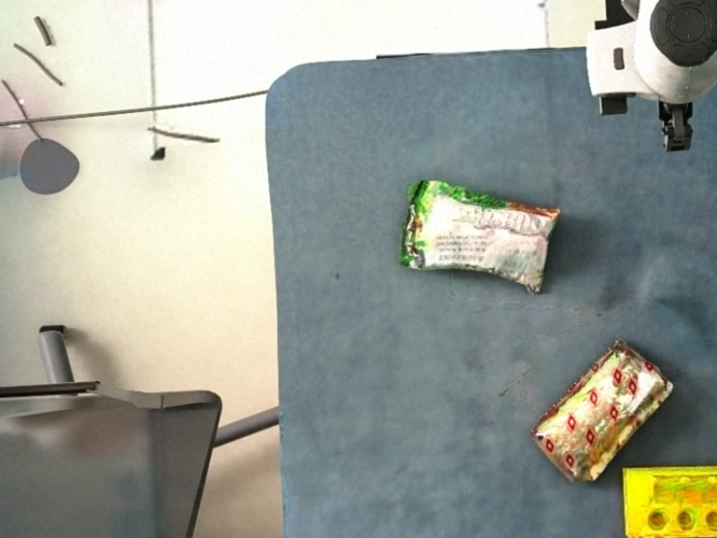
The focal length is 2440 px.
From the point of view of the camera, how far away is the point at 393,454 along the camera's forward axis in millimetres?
2846

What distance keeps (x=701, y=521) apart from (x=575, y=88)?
1.735 ft

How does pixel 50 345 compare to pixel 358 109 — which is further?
pixel 50 345

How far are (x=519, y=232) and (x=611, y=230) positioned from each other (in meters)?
0.114

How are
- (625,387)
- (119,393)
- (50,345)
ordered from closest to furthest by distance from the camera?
(625,387) → (119,393) → (50,345)

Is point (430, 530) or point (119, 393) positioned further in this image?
point (119, 393)

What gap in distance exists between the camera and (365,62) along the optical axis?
2898 millimetres

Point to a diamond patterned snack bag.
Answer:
(617,375)

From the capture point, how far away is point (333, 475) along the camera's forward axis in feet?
9.354

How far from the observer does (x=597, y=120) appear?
285.3 centimetres

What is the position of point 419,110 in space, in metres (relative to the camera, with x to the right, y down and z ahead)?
(0.072, -0.187, 2.874)

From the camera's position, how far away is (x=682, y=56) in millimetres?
2207

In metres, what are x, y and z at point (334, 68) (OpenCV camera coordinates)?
(-0.028, -0.238, 2.893)

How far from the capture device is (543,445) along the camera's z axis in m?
2.796

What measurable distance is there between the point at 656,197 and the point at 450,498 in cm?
42.5

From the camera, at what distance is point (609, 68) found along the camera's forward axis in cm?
235.3

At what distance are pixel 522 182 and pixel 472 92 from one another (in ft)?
0.401

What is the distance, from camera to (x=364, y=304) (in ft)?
9.393
